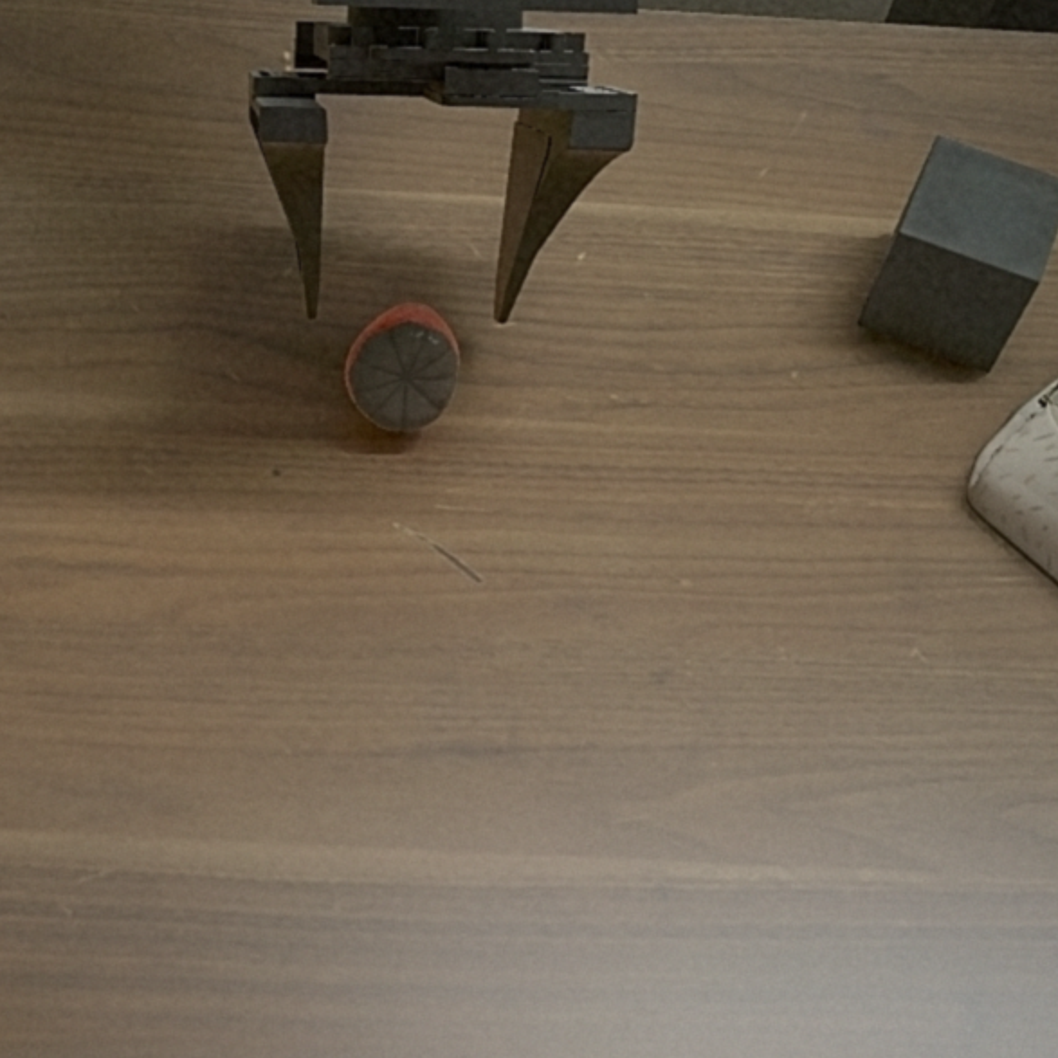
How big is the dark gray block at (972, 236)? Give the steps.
True size ≈ 7.3 cm
Opposite edges: (930, 351), (1002, 156)
Apparent size = √((1002 − 930)² + (351 − 156)²) = 208 px
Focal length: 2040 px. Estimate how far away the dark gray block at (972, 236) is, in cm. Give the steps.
Distance = focal length × true size ÷ apparent size = 2040 × 7.3 ÷ 208 = 71.6 cm
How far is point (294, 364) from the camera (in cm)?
75.1
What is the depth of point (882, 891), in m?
0.661
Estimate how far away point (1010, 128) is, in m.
0.826
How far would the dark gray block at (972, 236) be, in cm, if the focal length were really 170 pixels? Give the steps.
Distance = focal length × true size ÷ apparent size = 170 × 7.3 ÷ 208 = 6.0 cm
